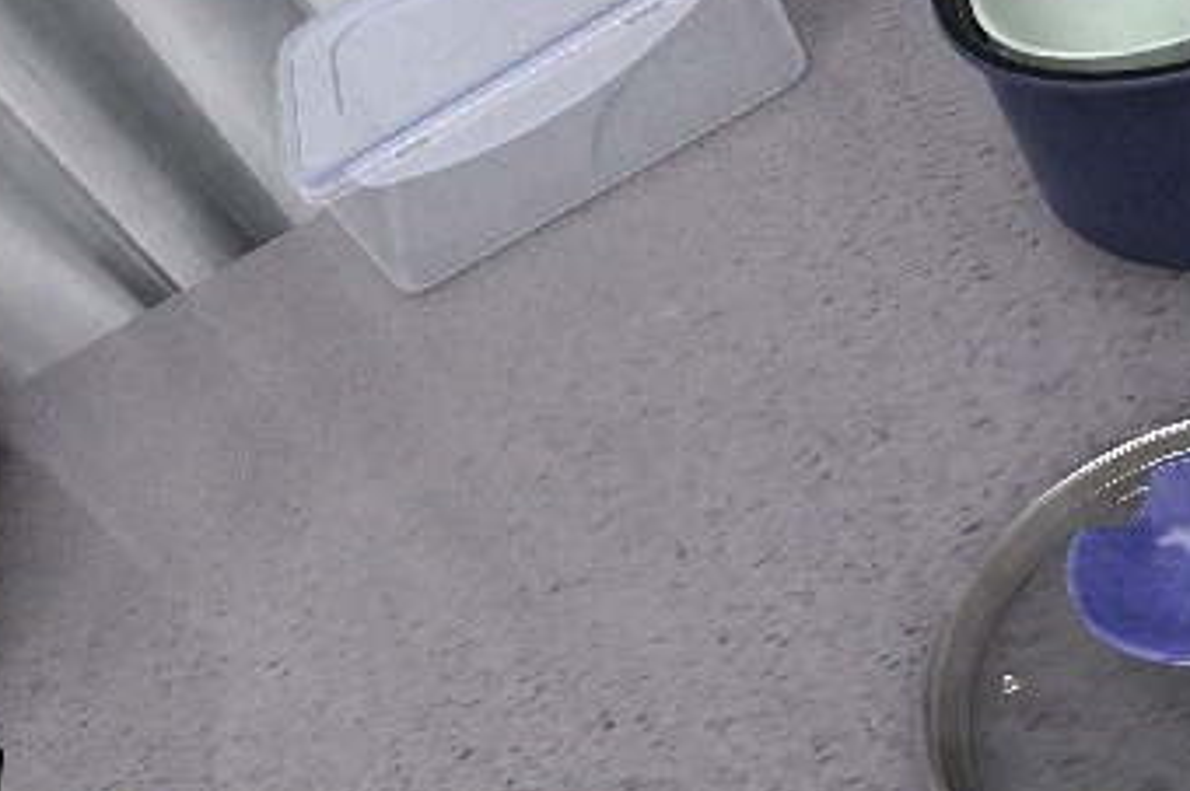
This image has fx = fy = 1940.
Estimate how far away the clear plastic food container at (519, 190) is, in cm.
75.8
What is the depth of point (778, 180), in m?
0.722
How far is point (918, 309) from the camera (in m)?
0.633
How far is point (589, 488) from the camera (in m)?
0.658
